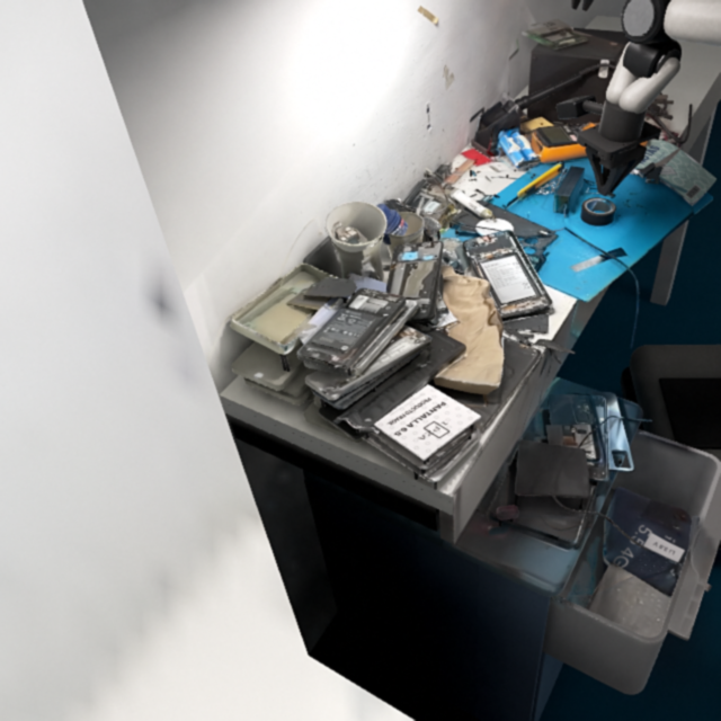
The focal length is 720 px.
- Determine whether point (x=641, y=718) is located at a distance greater than 230 centimetres from the camera. Answer in JSON.
- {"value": false}
- How far does point (x=471, y=380) lie from the point of view of this shot, in centimetres? Answer in JSON.
- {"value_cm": 86.1}
- Give me the depth of the opened black phone at (x=371, y=319). Give it in centimetres. Answer in JSON.
- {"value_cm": 88.6}
